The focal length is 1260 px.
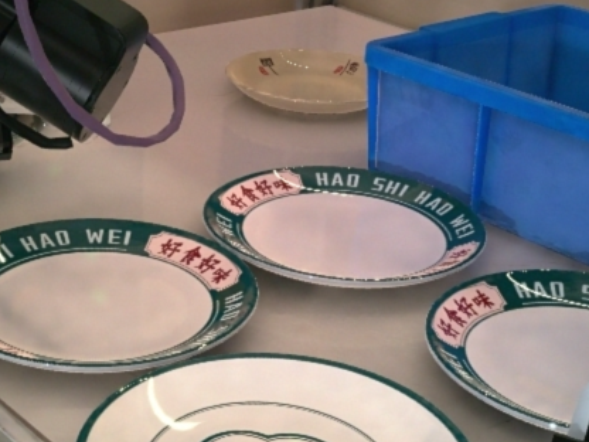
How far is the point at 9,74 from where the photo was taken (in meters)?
0.631

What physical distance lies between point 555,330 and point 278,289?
0.163m

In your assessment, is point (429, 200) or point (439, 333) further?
point (429, 200)

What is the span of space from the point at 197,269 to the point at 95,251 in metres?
0.067

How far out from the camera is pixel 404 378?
67.4cm

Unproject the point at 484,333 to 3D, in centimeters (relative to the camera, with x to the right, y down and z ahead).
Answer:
(10.6, 6.3, 71.0)

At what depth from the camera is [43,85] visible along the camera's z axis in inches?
24.74

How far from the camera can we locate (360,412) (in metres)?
0.620

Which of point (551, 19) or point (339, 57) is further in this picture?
point (339, 57)

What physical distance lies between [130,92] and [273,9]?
1.248 feet

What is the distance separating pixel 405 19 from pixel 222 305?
0.741 m

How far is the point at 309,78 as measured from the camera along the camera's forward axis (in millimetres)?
1132

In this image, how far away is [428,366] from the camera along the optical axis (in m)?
0.689

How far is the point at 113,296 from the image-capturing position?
0.720 metres

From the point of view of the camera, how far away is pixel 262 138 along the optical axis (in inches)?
39.37

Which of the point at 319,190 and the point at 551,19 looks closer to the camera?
the point at 319,190

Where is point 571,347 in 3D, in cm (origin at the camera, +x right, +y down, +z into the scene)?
(15.3, 7.0, 70.5)
